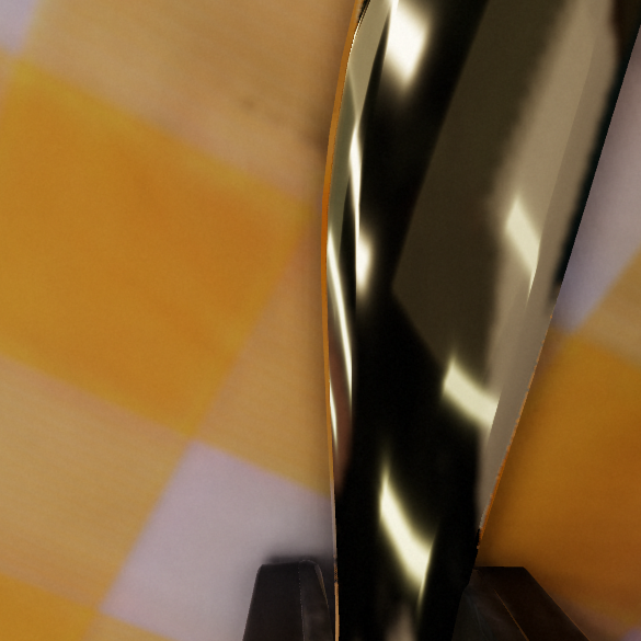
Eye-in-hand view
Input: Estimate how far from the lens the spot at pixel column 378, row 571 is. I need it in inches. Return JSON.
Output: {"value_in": 2.6}
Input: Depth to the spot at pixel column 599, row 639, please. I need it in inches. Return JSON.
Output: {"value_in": 3.1}
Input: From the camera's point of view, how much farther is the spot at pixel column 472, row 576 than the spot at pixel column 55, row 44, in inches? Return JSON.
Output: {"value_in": 0.9}
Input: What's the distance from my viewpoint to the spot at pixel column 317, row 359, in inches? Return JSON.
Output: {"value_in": 2.4}
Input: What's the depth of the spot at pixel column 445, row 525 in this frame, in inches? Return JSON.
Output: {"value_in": 2.5}
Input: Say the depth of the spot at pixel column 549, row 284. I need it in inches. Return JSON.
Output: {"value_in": 2.1}
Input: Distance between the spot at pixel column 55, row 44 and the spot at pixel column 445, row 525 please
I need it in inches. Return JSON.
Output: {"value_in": 2.1}
